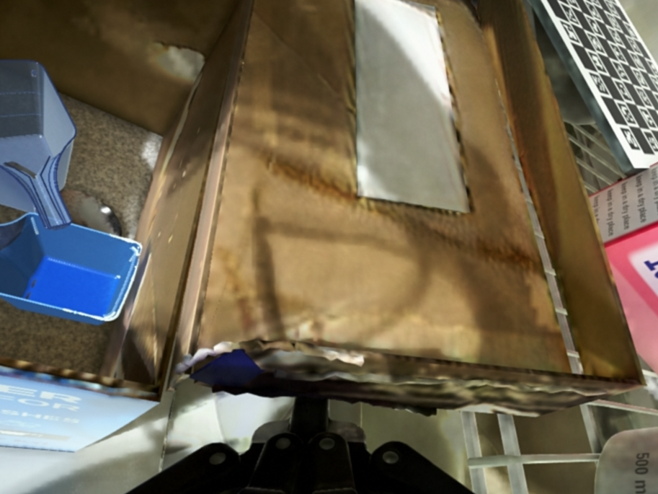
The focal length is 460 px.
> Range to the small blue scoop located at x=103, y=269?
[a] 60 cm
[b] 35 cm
[b]
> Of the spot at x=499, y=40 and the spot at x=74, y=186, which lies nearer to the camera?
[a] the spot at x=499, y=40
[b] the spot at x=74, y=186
[a]
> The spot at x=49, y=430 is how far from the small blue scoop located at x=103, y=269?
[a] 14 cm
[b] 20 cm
[a]
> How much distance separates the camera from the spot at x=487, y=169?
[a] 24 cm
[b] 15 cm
[a]
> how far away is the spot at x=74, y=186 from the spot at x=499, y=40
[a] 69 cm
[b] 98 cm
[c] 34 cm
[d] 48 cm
[c]
